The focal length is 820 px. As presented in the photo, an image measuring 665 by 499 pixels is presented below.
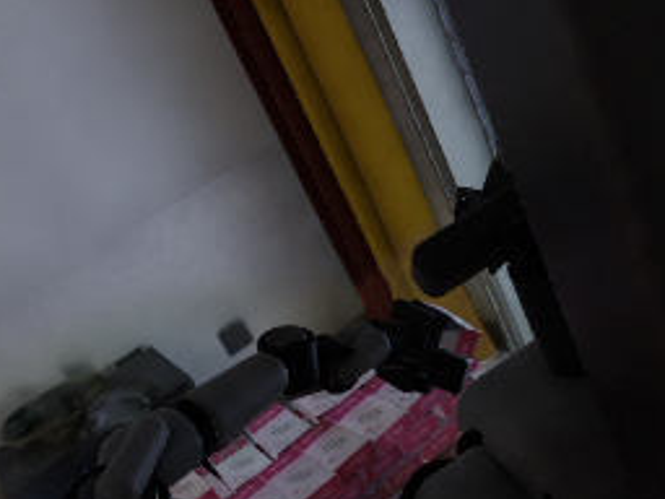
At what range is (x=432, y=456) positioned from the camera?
1.116 metres

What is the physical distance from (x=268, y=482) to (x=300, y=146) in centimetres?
126.8

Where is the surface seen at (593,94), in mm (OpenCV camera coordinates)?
(112, -66, 359)

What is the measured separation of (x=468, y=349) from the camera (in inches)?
40.27

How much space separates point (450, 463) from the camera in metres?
0.605

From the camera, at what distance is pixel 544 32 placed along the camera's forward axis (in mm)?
366

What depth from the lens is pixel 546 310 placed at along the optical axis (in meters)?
0.574

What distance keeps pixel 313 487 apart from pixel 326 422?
14.1 cm

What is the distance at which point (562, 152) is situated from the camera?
402 millimetres

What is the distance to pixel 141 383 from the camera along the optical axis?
1979mm

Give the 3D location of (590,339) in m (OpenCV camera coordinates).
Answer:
(0.152, 0.053, 0.476)

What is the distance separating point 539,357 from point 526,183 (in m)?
0.230

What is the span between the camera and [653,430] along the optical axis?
0.466m

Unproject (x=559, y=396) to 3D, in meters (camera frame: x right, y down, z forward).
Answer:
(0.165, 0.107, 0.585)

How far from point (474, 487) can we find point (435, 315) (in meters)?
0.400

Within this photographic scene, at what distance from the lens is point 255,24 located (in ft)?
6.905

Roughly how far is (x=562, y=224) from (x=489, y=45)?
10.1cm
